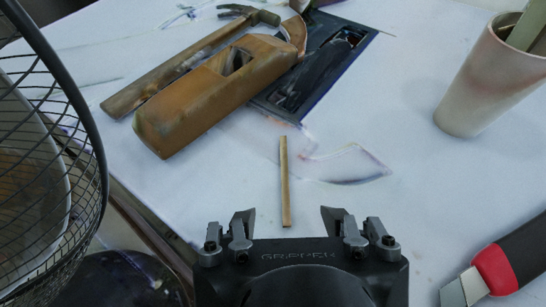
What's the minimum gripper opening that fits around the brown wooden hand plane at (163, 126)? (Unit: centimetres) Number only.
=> 7.0
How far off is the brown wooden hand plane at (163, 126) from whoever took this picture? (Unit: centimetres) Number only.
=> 27.4
